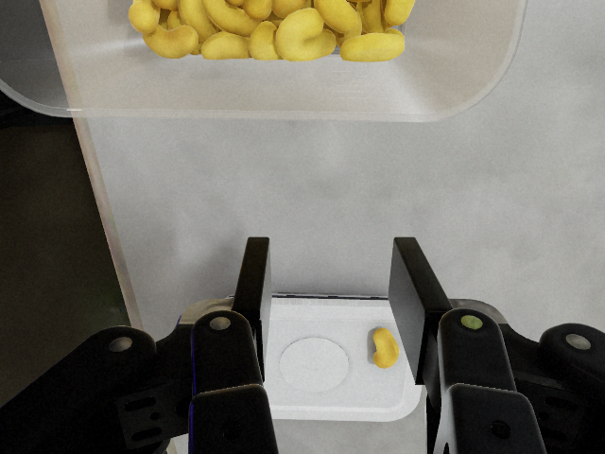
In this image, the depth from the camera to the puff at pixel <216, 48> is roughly 0.231 m.
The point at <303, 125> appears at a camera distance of 0.285 m.
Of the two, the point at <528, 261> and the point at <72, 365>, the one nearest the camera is the point at <72, 365>.
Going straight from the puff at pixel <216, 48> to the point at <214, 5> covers 0.020 m.
